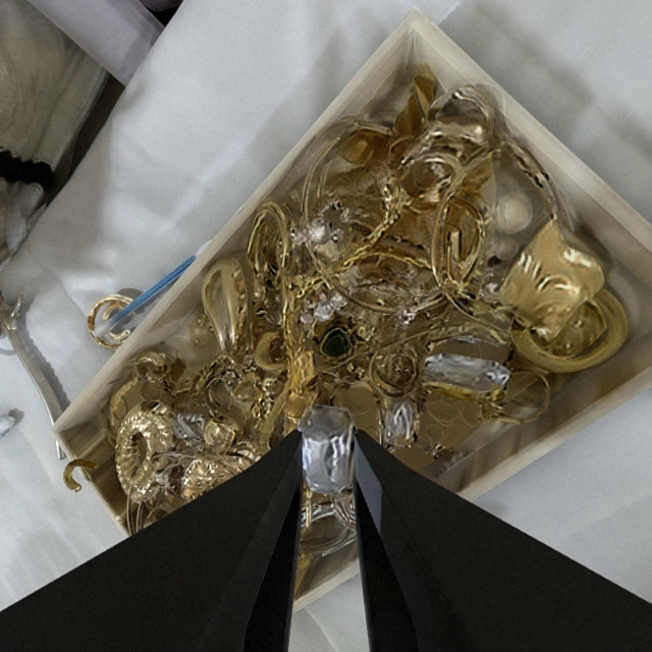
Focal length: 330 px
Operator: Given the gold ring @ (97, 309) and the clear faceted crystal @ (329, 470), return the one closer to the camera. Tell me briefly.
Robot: Going with the clear faceted crystal.
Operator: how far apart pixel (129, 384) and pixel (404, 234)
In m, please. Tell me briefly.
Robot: It comes to 0.136 m.
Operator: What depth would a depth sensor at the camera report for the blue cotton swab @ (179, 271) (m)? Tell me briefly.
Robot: Somewhere near 0.141 m.
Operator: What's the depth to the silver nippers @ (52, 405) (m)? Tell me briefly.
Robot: Depth: 0.169 m.
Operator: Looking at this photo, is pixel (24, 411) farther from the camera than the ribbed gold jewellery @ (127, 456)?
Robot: yes
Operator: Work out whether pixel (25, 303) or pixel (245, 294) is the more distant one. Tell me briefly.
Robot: Farther: pixel (25, 303)
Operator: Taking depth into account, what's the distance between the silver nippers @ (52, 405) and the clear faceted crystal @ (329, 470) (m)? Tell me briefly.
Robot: Estimated: 0.161 m.
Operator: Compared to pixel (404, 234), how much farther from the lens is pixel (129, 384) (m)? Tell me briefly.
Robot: Pixel (129, 384) sits 0.045 m further back.
